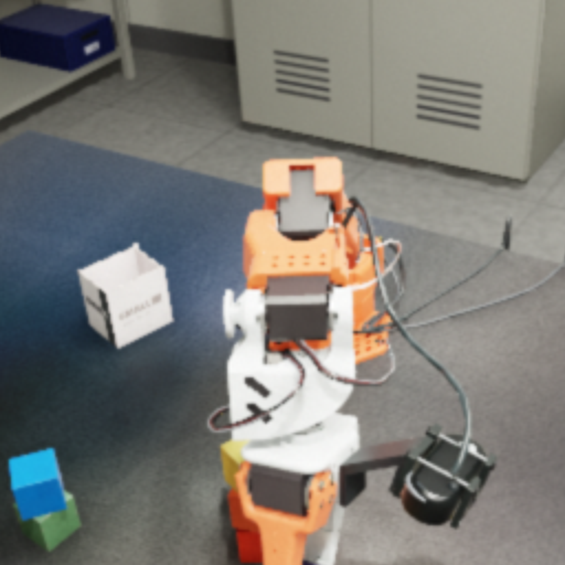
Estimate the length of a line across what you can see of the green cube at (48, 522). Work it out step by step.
Physical size ≈ 3.7 cm
Edge pixels: (22, 530), (76, 515)
Size in the image = √((76 − 22)² + (530 − 515)²) = 56 px
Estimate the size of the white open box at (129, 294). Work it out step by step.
Physical size ≈ 7.7 cm
Edge pixels: (88, 314), (165, 277)
Size in the image = √((165 − 88)² + (314 − 277)²) = 85 px
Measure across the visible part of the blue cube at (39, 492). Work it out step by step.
Physical size ≈ 4.0 cm
Edge pixels: (29, 455), (45, 514)
Size in the image = √((45 − 29)² + (514 − 455)²) = 61 px
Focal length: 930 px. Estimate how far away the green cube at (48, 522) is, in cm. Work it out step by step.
Depth = focal length × physical size ÷ size in the image = 930 × 3.7 ÷ 56 = 61.4 cm
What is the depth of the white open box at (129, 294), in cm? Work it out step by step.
Depth = focal length × physical size ÷ size in the image = 930 × 7.7 ÷ 85 = 84.2 cm
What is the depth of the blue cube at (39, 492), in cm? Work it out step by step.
Depth = focal length × physical size ÷ size in the image = 930 × 4.0 ÷ 61 = 61.0 cm
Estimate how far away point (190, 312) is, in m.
0.84
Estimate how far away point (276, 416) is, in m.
0.47
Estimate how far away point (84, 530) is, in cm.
63.9
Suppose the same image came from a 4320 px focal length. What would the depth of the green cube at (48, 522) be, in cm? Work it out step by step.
Depth = focal length × physical size ÷ size in the image = 4320 × 3.7 ÷ 56 = 285.4 cm
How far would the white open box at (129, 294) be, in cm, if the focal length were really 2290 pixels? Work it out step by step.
Depth = focal length × physical size ÷ size in the image = 2290 × 7.7 ÷ 85 = 207.4 cm
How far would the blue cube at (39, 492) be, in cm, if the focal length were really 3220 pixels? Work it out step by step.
Depth = focal length × physical size ÷ size in the image = 3220 × 4.0 ÷ 61 = 211.1 cm
